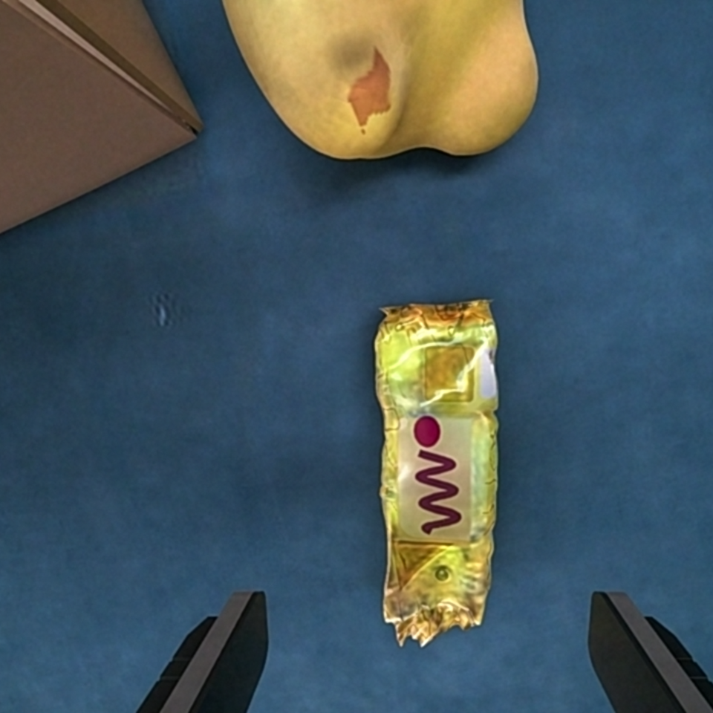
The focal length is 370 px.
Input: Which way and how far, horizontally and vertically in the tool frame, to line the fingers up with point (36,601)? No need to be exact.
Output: 26 cm to the left, then 12 cm down
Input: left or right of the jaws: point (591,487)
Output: Right
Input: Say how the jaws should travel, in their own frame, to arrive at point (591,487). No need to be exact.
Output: 11 cm to the right, then 3 cm down, then 13 cm forward
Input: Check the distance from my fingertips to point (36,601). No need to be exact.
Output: About 32 cm
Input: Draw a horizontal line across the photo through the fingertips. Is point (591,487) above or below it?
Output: Above
